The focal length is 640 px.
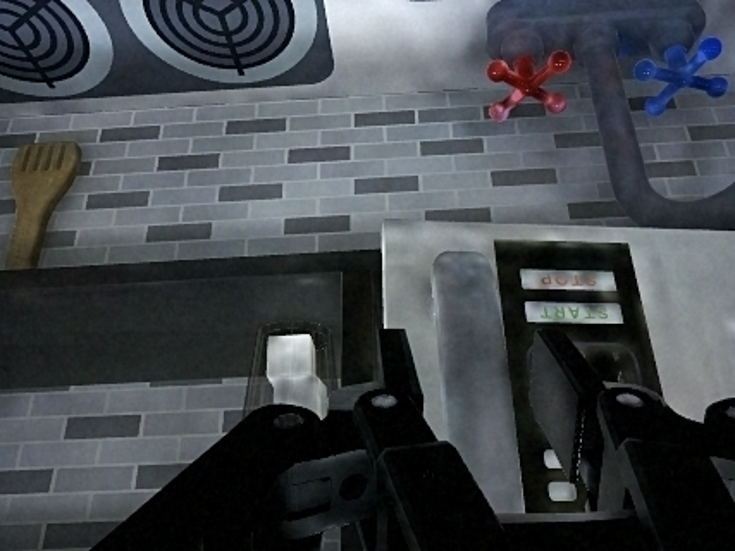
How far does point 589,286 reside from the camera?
214mm

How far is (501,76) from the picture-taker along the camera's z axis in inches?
14.16

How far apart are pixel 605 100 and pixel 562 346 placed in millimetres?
250

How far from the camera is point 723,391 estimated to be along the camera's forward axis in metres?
0.200

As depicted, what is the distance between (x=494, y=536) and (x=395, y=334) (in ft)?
0.267

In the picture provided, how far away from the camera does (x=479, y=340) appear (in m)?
0.170

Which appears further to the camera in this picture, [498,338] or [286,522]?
[498,338]

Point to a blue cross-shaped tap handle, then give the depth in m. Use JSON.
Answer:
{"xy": [646, 68], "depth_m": 0.359}

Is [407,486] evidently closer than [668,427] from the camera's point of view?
Yes

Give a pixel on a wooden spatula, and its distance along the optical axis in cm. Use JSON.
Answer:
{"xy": [31, 185], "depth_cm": 43.6}

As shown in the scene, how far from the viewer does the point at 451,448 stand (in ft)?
0.320

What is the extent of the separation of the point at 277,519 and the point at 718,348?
160 mm

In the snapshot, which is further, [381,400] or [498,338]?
[498,338]

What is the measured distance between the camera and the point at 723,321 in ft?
0.694

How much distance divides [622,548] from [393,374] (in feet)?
0.198

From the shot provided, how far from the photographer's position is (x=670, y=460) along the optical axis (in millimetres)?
95

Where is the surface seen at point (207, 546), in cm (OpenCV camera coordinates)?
(-2.2, 3.7, 8.9)

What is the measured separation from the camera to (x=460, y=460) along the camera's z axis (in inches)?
3.72

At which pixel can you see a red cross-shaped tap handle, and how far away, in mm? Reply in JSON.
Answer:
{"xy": [524, 76], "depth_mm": 373}

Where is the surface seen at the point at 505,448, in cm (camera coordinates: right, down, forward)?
(3.4, 4.2, 15.7)
